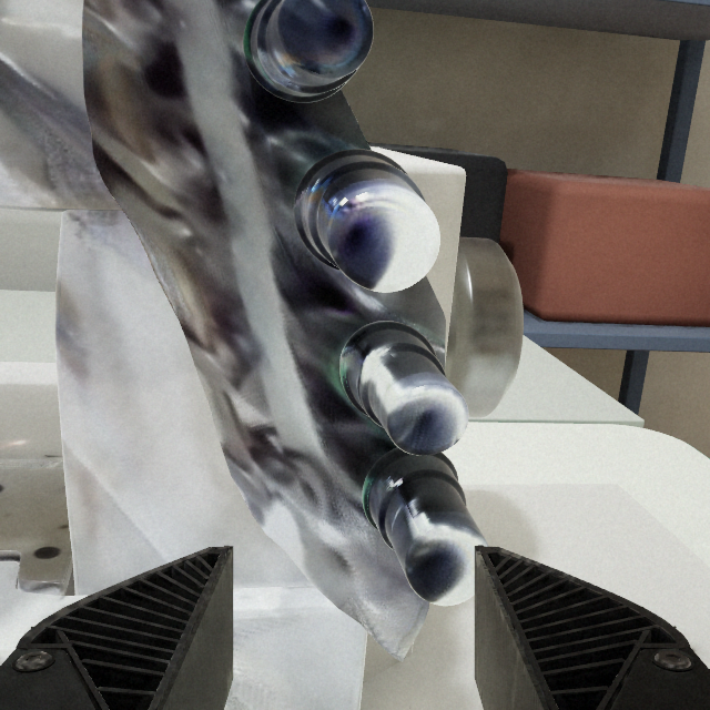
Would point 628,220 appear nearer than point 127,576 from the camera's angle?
No

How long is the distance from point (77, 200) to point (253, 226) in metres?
0.055

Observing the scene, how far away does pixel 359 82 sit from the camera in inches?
59.96

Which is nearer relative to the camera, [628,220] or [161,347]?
[161,347]

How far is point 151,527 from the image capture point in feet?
0.851

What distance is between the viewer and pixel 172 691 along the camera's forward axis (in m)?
0.107

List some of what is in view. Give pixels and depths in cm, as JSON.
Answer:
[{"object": "tension knob", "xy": [435, 528], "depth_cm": 19.1}]

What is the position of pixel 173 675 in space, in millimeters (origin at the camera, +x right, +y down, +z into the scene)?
(-24, 42, 110)

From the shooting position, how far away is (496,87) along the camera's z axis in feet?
5.148

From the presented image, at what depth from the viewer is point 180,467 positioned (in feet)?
0.839

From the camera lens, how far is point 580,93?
1601 mm

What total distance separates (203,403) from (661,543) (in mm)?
352

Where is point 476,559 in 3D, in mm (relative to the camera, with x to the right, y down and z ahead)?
(22, 38, 155)

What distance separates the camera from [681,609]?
43.1 centimetres

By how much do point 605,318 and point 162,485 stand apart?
117.8cm

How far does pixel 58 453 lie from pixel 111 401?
0.133 metres

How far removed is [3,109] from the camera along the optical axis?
0.707ft

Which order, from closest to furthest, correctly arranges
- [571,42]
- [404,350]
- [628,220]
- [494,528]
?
1. [404,350]
2. [494,528]
3. [628,220]
4. [571,42]
